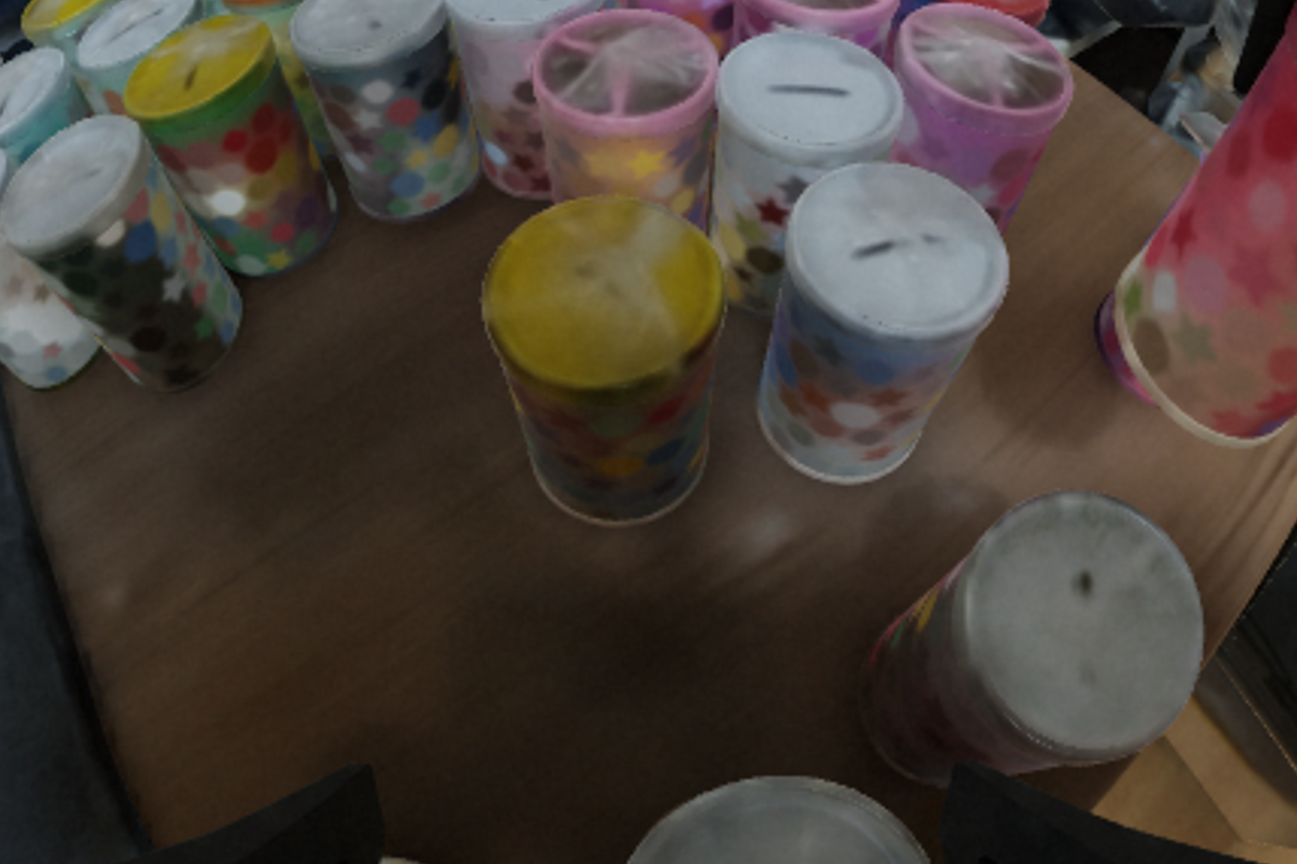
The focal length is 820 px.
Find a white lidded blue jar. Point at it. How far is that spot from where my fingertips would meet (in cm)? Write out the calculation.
Where the fingertips would meet: pixel (664, 811), depth ≈ 10.3 cm
White lidded blue jar: pixel (850, 432), depth ≈ 24.5 cm
Ahead = object depth - fingertip depth = 24.5 - 10.3 = 14.2 cm
Right of the fingertips ≈ 6.0 cm
Down from the fingertips ≈ -4.2 cm
Total distance = √(ahead² + right² + down²) = √(14.2² + 6.0² + (-4.2)²) = 16.0 cm
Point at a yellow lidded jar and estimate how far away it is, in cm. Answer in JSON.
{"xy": [583, 453], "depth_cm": 22.3}
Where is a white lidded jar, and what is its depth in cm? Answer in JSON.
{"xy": [404, 162], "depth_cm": 31.0}
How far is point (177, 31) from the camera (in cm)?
27.1
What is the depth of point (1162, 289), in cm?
16.2
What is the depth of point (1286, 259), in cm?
12.4
